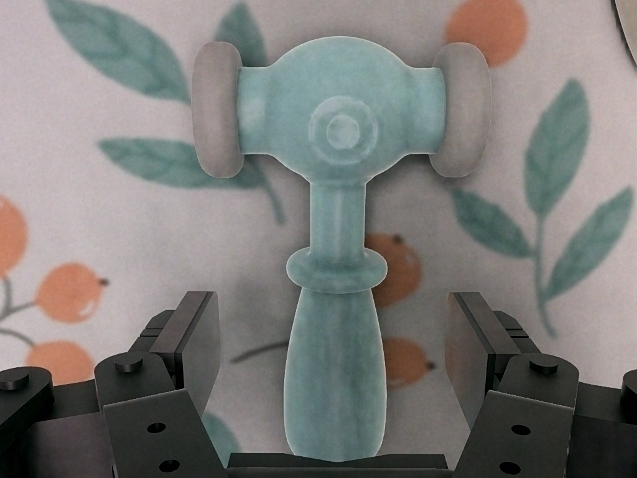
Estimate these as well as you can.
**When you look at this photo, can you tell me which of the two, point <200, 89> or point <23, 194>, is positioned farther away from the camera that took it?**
point <23, 194>

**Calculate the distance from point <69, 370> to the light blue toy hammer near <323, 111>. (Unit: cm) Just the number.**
12.6

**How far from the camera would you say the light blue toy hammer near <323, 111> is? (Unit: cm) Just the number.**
14.1

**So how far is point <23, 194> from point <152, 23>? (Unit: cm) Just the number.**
6.5

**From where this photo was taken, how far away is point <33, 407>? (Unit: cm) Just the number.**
10.1

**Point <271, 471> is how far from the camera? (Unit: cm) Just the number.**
8.4

